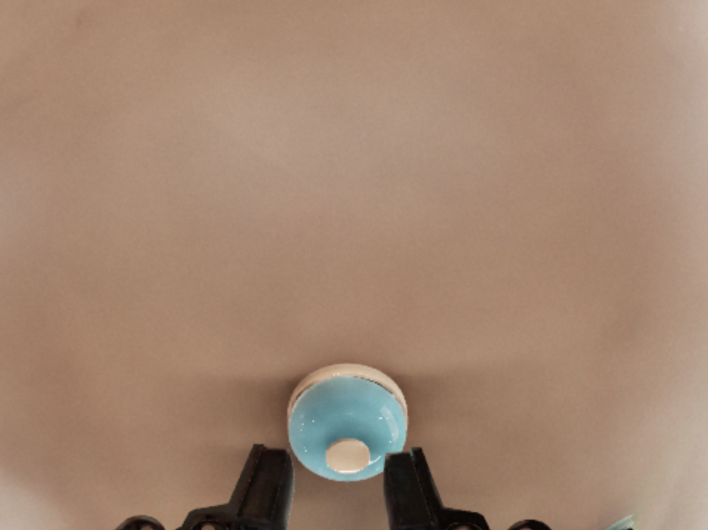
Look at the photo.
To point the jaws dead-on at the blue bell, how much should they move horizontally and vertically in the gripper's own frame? 0.6 cm left, then 1.8 cm up
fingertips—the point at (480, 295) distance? approx. 11.1 cm
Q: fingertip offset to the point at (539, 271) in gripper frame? 11.3 cm right, then 7.9 cm up, then 4.4 cm forward
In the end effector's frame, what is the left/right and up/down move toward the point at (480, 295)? 7.5 cm right, then 6.8 cm up
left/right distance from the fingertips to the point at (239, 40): 6.0 cm left
